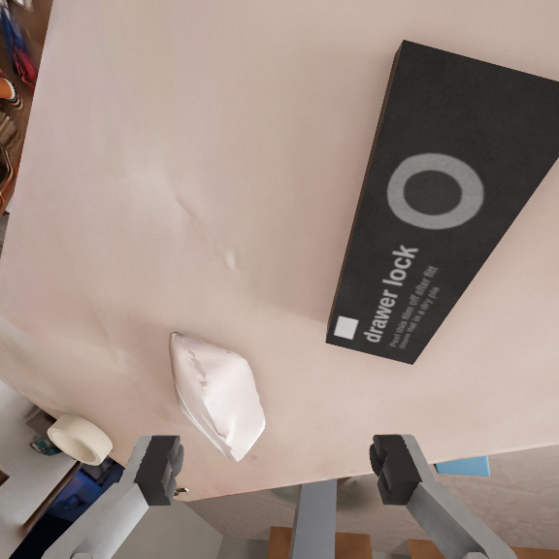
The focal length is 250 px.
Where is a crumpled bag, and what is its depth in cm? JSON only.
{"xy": [216, 393], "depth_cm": 17.7}
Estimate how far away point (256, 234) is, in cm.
16.2
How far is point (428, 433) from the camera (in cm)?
20.8
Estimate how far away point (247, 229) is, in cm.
16.2
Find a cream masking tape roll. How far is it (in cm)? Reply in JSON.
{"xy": [76, 443], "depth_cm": 41.3}
